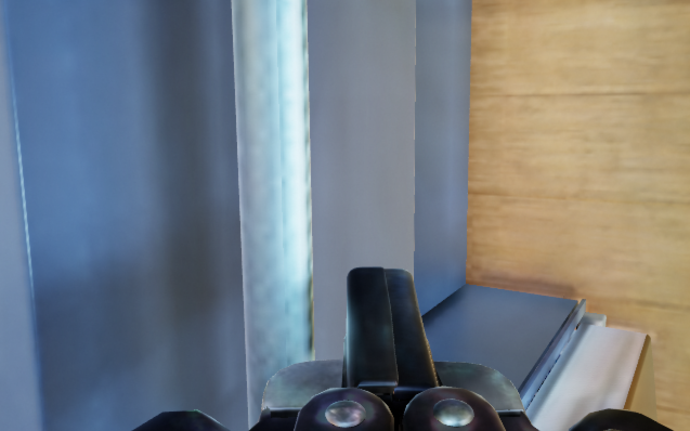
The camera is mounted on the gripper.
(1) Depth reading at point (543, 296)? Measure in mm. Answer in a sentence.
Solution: The depth is 919 millimetres.
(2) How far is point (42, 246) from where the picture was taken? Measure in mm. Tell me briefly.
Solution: Depth: 108 millimetres.
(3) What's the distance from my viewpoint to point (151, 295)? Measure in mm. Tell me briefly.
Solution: Close to 131 millimetres.
